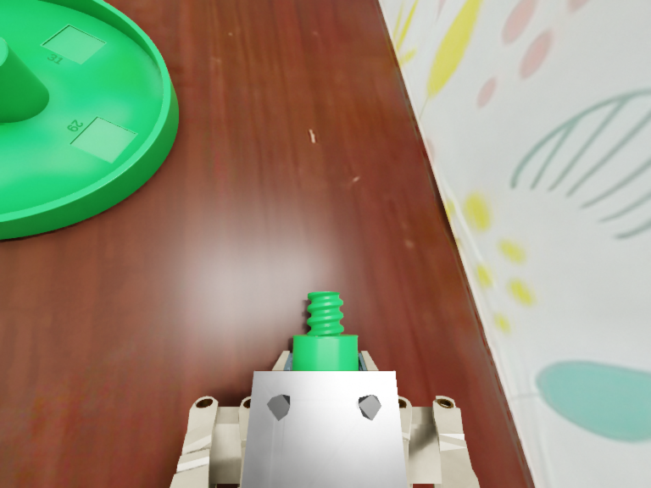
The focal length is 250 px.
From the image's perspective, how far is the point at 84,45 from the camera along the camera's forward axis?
195 millimetres

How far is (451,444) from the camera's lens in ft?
0.252

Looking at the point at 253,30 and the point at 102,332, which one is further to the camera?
the point at 253,30

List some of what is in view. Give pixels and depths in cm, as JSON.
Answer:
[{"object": "green column", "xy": [323, 354], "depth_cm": 13.7}]

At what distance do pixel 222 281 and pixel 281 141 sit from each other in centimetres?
13.3

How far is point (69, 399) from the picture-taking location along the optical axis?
0.446 ft

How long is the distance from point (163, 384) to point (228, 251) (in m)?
0.090

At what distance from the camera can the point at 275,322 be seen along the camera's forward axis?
17.5 centimetres

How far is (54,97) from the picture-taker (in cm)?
17.6

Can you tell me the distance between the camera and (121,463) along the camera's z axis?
13.4 cm

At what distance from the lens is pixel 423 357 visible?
7.72 inches

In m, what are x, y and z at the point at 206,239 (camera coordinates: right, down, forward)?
(-0.088, -0.003, 0.180)

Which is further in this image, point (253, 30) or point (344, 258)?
point (253, 30)

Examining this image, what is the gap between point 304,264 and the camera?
19.4cm

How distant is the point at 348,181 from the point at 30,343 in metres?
0.238

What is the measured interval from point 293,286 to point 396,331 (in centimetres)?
9.0

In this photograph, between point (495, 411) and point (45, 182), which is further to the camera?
point (495, 411)

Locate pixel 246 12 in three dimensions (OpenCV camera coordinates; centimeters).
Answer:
(-8.4, -24.5, 26.0)
